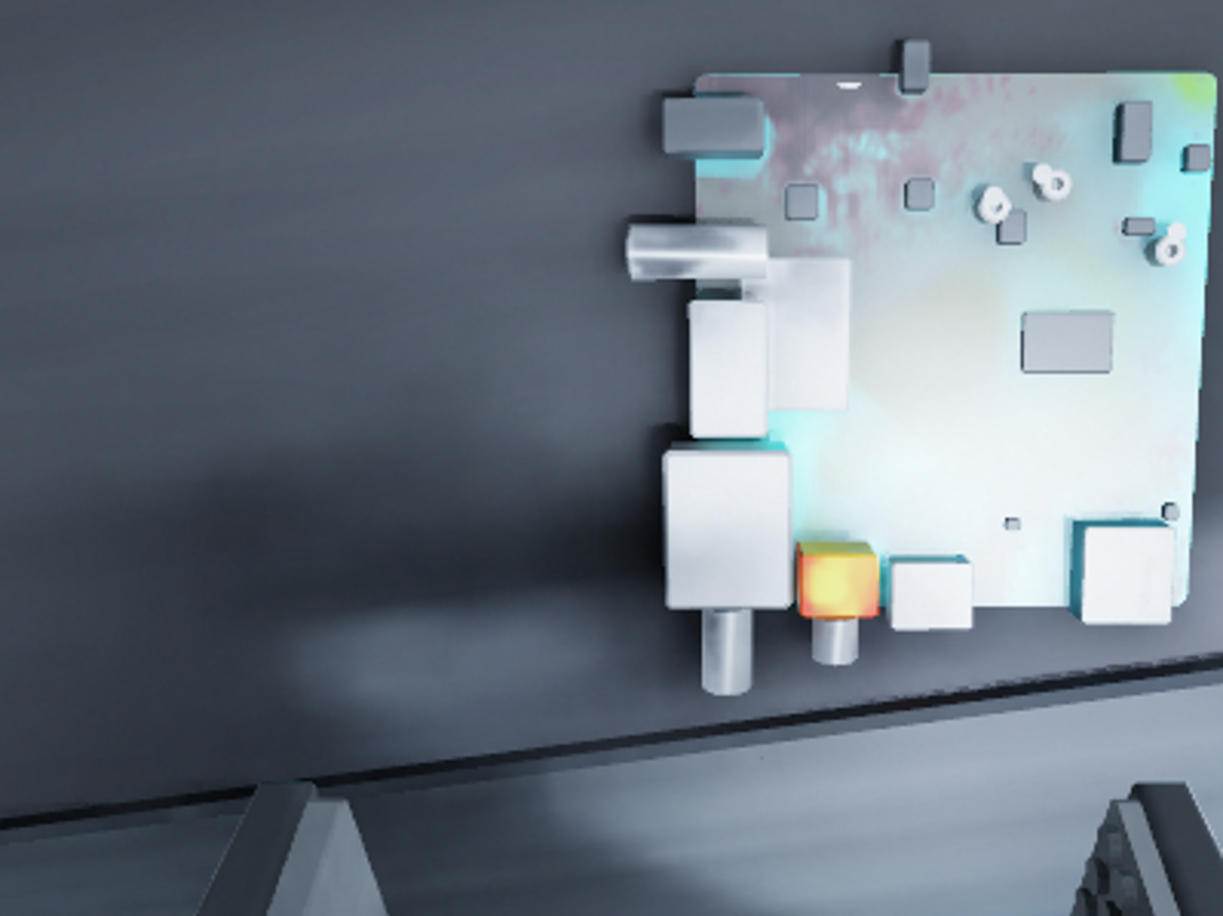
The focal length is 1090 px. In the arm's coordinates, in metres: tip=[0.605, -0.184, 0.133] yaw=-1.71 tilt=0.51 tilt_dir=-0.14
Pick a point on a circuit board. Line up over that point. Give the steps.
Circuit board: pixel (988, 292)
Going straight down, the gripper lands at: (724, 579)
Gap right in the picture ≈ 0.046 m
Gap up in the picture ≈ 0.049 m
Picture right, in the arm's axes = (cos(yaw), sin(yaw)) = (cos(-1.71), sin(-1.71)) = (-0.139, -0.990)
Picture up, in the arm's axes = (-sin(yaw), cos(yaw)) = (0.990, -0.139)
Move = gap right * picture right + gap up * picture up = 0.046 * (-0.139, -0.990) + 0.049 * (0.990, -0.139) = (0.042, -0.052) m
Goal = tip + move = (0.605, -0.184) + (0.042, -0.052) = (0.647, -0.236) m
Distance to move = sqrt(0.042^2 + (-0.052)^2) = 0.067 m
Already lined up (within 0.02 m)? 0.067 >= 0.02, so no
